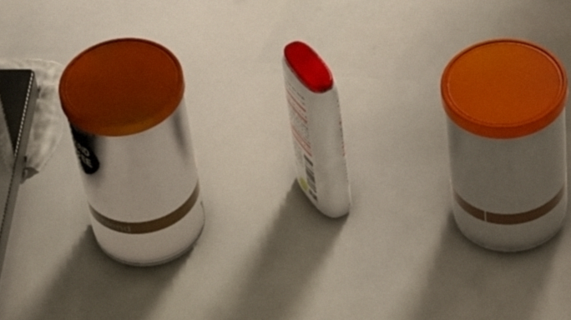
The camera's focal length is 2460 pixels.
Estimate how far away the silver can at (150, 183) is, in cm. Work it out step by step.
True size: about 7.2 cm
Opposite edges: (85, 197), (198, 174)
Size in pixels = sqrt((198 - 85)^2 + (197 - 174)^2) = 115 px
Distance from the camera = focal length * true size / size in pixels = 2460 * 7.2 / 115 = 154.0 cm
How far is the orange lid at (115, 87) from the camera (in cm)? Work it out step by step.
True size: about 7.6 cm
Opposite edges: (60, 102), (182, 71)
Size in pixels = sqrt((182 - 60)^2 + (102 - 71)^2) = 126 px
Distance from the camera = focal length * true size / size in pixels = 2460 * 7.6 / 126 = 148.4 cm
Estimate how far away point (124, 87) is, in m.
1.480
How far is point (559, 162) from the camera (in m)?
1.496
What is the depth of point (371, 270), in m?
1.530
